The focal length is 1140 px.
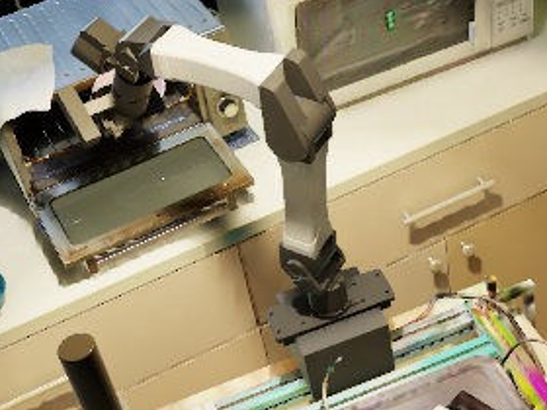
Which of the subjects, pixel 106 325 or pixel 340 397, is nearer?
pixel 340 397

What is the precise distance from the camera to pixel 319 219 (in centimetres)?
164.3

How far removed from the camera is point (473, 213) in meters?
2.22

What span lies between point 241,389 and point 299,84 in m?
0.61

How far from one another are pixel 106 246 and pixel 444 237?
0.69 m

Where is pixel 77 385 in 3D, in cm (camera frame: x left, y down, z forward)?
(19.0, 17.5, 113.0)

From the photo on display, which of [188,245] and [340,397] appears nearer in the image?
[340,397]

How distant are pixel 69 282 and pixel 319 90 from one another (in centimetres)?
64.4

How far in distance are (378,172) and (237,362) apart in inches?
17.91

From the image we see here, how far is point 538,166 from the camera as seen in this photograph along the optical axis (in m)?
2.22

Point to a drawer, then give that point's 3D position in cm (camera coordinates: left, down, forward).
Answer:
[409,223], at (-25.2, 3.4, 210.6)

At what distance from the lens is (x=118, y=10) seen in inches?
81.32

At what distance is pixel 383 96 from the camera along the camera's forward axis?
7.122ft

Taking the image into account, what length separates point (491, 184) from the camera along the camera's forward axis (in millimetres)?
2143

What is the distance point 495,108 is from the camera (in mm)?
2090

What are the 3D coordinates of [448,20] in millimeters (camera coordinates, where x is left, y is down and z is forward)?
(-327, -345, 2104)

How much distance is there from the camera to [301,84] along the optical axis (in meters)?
1.52
